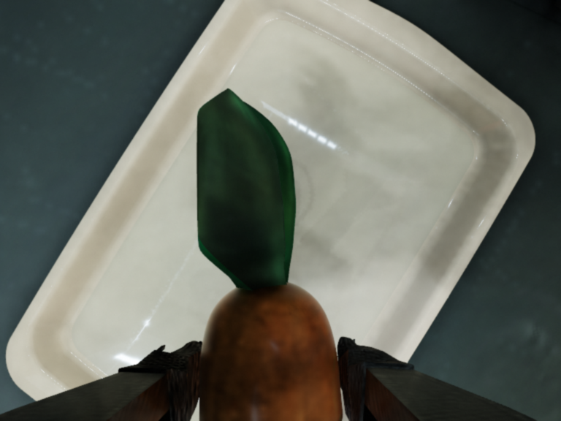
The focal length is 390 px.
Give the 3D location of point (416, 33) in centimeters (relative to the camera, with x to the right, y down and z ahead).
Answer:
(5.9, -7.7, 17.1)

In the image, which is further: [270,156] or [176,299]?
[176,299]

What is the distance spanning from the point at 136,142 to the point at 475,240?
15.1cm

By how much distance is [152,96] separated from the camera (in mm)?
182

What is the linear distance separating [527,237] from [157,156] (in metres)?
0.173

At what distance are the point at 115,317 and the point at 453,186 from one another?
0.165 meters

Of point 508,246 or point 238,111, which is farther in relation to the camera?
point 508,246

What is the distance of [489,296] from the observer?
182 millimetres

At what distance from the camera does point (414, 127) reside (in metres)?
0.180

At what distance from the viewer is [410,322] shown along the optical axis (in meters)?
0.170

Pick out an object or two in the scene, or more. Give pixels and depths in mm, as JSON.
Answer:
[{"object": "orange toy carrot", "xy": [272, 373], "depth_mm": 92}]

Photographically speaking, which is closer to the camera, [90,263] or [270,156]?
[270,156]

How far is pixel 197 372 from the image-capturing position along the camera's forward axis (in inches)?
4.46

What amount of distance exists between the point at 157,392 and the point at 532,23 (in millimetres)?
215

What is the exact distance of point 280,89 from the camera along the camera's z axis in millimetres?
180

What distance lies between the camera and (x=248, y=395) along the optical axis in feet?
0.304

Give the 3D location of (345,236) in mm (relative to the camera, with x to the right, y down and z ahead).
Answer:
(30, 12, 179)

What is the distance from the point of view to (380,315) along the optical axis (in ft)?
0.589
